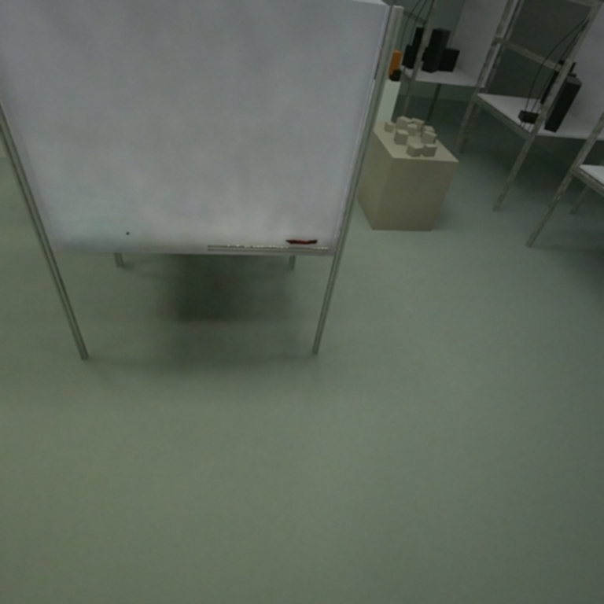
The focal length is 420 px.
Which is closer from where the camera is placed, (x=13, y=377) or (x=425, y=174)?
(x=13, y=377)

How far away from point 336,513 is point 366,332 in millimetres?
1133

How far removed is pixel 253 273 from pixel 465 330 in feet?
4.85

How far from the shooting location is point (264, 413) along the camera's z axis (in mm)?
2101

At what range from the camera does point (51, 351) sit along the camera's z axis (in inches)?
86.77

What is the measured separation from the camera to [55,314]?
7.870 feet

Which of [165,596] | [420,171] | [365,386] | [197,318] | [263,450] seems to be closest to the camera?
[165,596]

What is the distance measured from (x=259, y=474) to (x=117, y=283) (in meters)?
1.54

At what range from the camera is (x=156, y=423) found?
1983mm

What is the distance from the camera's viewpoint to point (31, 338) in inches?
88.58

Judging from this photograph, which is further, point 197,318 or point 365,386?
point 197,318

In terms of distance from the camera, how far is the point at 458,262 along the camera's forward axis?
336.0cm

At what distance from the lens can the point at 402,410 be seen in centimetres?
222.2

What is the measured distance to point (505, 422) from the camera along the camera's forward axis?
2.25 m

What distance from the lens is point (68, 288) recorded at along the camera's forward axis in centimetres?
256.6

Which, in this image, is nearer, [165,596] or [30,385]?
[165,596]

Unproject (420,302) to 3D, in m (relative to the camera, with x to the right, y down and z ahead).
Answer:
(0.829, 0.003, 2.918)

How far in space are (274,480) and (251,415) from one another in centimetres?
34.5

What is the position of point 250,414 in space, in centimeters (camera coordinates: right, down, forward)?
(-25.8, 56.4, 208.4)

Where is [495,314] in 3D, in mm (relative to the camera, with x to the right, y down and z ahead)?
(1364, 86, 2932)

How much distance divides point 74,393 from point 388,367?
65.79 inches

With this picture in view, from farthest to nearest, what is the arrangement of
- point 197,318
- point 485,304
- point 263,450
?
point 485,304 > point 197,318 > point 263,450

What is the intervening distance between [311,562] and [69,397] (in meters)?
1.35
